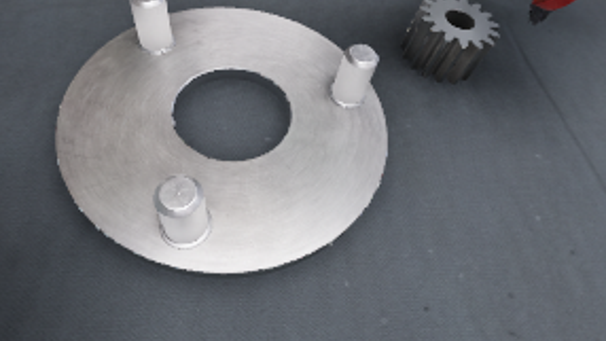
The real width of the silver carrier at (x=331, y=90) is roughly 13.2 cm.
From where the picture was taken, the silver gear at (x=450, y=28) is about 18.2 cm away.
In reality, the silver gear at (x=450, y=28) is 4.0 cm wide.
The silver carrier at (x=331, y=90) lies at roughly 17.2 cm from the camera.
